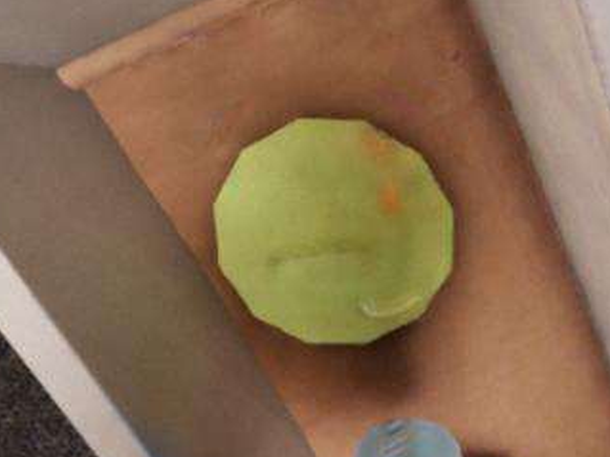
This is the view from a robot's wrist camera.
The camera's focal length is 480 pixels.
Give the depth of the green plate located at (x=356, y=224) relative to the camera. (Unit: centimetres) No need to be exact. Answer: 20 centimetres
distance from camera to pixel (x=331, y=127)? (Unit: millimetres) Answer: 186 millimetres
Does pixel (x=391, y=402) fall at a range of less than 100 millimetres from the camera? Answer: no
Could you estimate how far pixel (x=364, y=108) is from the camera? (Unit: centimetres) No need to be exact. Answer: 19 centimetres
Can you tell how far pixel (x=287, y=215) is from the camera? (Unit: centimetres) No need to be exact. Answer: 20 centimetres
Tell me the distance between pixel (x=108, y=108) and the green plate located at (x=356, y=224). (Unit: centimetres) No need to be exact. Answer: 10 centimetres
